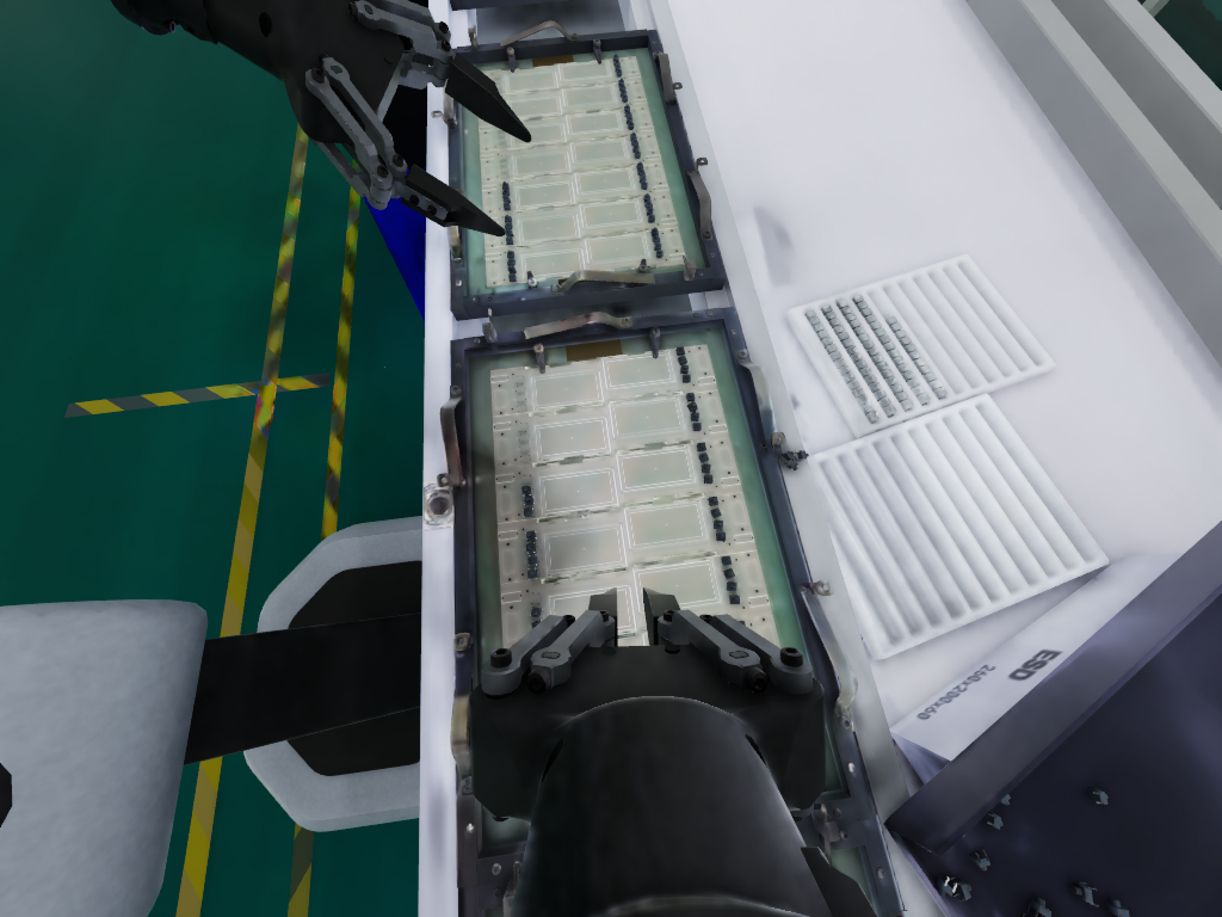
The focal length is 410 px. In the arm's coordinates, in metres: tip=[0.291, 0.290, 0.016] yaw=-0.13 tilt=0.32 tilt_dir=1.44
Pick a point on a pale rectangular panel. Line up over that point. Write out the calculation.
Pale rectangular panel: pixel (682, 472)
Going straight down, the gripper lands at: (626, 592)
Error right in the picture: about 0.045 m
Error up in the picture: about 0.089 m
Picture right, in the arm's axes = (cos(yaw), sin(yaw)) = (cos(-0.13), sin(-0.13)) = (0.992, -0.130)
Picture up, in the arm's axes = (-sin(yaw), cos(yaw)) = (0.130, 0.992)
Move = error right * picture right + error up * picture up = 0.045 * (0.992, -0.130) + 0.089 * (0.130, 0.992) = (0.056, 0.082) m
Target = tip + move = (0.291, 0.290) + (0.056, 0.082) = (0.347, 0.372) m
Distance to move = sqrt(0.056^2 + 0.082^2) = 0.099 m
Lined up already (within 0.02 m)? 0.099 >= 0.02, so no
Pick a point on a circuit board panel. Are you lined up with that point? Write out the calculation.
Circuit board panel: pixel (504, 262)
Going straight down, the gripper lands at: (626, 592)
Error right in the picture: about -0.109 m
Error up in the picture: about 0.295 m
Picture right, in the arm's axes = (cos(yaw), sin(yaw)) = (cos(-0.13), sin(-0.13)) = (0.992, -0.130)
Picture up, in the arm's axes = (-sin(yaw), cos(yaw)) = (0.130, 0.992)
Move = error right * picture right + error up * picture up = -0.109 * (0.992, -0.130) + 0.295 * (0.130, 0.992) = (-0.070, 0.307) m
Target = tip + move = (0.291, 0.290) + (-0.070, 0.307) = (0.221, 0.597) m
Distance to move = sqrt((-0.070)^2 + 0.307^2) = 0.315 m
Lined up (within 0.02 m)? 0.315 >= 0.02, so no
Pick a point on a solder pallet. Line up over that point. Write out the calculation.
Solder pallet: pixel (517, 299)
Going straight down, the gripper lands at: (626, 592)
Error right in the picture: about -0.091 m
Error up in the picture: about 0.244 m
Picture right, in the arm's axes = (cos(yaw), sin(yaw)) = (cos(-0.13), sin(-0.13)) = (0.992, -0.130)
Picture up, in the arm's axes = (-sin(yaw), cos(yaw)) = (0.130, 0.992)
Move = error right * picture right + error up * picture up = -0.091 * (0.992, -0.130) + 0.244 * (0.130, 0.992) = (-0.059, 0.254) m
Target = tip + move = (0.291, 0.290) + (-0.059, 0.254) = (0.232, 0.544) m
Distance to move = sqrt((-0.059)^2 + 0.254^2) = 0.261 m
Lined up already (within 0.02 m)? 0.261 >= 0.02, so no
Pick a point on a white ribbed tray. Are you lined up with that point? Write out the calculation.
White ribbed tray: pixel (967, 506)
Going straight down, the gripper lands at: (626, 592)
Error right in the picture: about 0.298 m
Error up in the picture: about 0.069 m
Picture right, in the arm's axes = (cos(yaw), sin(yaw)) = (cos(-0.13), sin(-0.13)) = (0.992, -0.130)
Picture up, in the arm's axes = (-sin(yaw), cos(yaw)) = (0.130, 0.992)
Move = error right * picture right + error up * picture up = 0.298 * (0.992, -0.130) + 0.069 * (0.130, 0.992) = (0.305, 0.030) m
Target = tip + move = (0.291, 0.290) + (0.305, 0.030) = (0.596, 0.320) m
Distance to move = sqrt(0.305^2 + 0.030^2) = 0.306 m
Lined up (within 0.02 m)? 0.306 >= 0.02, so no
